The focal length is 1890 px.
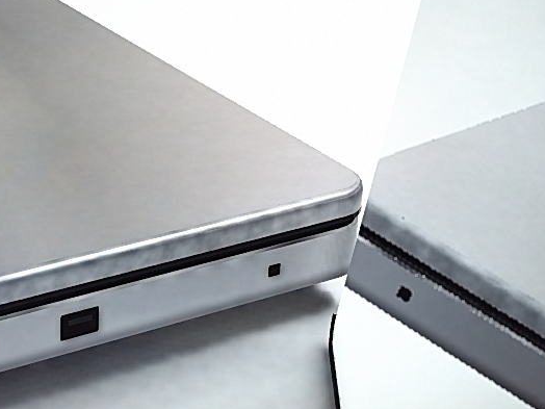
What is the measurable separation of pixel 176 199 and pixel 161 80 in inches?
2.37

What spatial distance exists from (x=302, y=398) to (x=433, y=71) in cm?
6.7

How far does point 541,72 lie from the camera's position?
0.234 m

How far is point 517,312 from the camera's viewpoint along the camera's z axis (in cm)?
22.4

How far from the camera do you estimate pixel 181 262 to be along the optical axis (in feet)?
1.101

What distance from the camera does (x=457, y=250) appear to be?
262 millimetres

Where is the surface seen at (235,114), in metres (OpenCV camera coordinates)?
(-0.008, -0.018, 0.387)

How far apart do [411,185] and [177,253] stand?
0.170ft

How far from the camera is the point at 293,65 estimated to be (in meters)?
0.486

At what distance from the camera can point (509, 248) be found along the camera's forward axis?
0.234 metres

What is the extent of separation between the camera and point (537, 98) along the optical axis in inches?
9.20

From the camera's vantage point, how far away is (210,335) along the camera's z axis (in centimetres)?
35.2

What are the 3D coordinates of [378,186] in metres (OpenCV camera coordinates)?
(0.019, -0.003, 0.332)

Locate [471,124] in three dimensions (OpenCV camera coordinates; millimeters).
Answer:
(28, -11, 267)

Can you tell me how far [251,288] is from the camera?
13.71 inches
